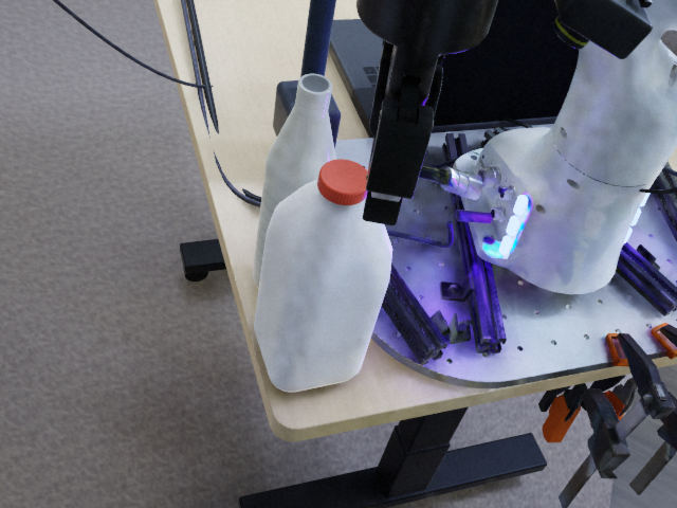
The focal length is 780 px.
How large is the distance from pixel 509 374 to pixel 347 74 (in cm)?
48.0

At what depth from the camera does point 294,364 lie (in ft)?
2.258

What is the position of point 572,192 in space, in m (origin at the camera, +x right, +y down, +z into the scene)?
(0.222, -0.059, 0.743)

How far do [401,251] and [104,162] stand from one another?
1269 mm

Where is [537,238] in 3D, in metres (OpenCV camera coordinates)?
(0.201, -0.015, 0.788)

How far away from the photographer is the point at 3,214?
1.773 metres

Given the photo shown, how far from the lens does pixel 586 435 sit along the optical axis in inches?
64.15

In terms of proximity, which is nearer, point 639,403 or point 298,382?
point 298,382

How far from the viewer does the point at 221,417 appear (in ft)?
4.997

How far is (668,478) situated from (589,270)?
99.8cm

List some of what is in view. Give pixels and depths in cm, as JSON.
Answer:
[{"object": "milk jug", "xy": [321, 266], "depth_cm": 60.1}, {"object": "thin cable", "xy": [198, 78], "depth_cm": 101.6}]

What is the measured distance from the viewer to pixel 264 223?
0.729 meters

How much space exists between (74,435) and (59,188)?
0.654m

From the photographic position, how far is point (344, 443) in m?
1.527

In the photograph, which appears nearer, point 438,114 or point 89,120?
point 438,114

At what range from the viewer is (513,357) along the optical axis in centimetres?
79.0

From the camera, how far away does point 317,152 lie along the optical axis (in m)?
0.661

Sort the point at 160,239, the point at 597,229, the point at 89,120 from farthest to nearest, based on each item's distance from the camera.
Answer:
the point at 89,120
the point at 160,239
the point at 597,229
